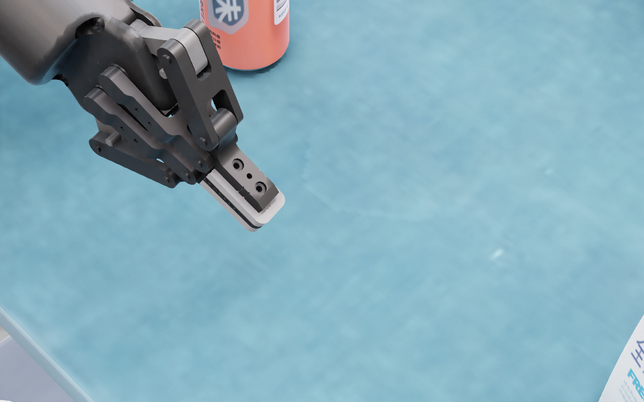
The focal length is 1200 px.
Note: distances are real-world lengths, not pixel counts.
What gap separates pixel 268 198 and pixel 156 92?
0.076 metres

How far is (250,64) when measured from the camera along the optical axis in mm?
762

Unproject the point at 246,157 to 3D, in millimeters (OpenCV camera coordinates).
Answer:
(-37, -22, 592)

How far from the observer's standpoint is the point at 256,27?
2.421ft

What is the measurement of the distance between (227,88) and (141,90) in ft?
0.138

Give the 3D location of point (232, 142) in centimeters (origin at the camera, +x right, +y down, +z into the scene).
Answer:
(-4.4, -2.9, 58.8)

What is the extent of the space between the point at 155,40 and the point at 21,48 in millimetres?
66

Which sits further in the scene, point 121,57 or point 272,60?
point 272,60

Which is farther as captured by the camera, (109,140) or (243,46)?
(243,46)

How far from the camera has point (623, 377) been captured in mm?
592

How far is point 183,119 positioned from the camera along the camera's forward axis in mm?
581

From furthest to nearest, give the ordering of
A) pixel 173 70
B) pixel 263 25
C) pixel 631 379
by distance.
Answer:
1. pixel 263 25
2. pixel 631 379
3. pixel 173 70

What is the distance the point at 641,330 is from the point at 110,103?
279mm

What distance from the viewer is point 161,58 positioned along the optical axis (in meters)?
0.541

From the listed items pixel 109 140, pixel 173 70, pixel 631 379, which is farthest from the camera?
pixel 109 140

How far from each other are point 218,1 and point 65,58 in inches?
6.42

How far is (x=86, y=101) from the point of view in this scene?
59.4cm

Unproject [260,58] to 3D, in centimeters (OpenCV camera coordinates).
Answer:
(-3.9, -9.0, 76.0)

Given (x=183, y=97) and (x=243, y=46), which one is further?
(x=243, y=46)

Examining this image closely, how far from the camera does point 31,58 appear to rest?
0.563 m

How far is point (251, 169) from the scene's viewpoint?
0.591 metres

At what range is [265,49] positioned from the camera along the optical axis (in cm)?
75.6
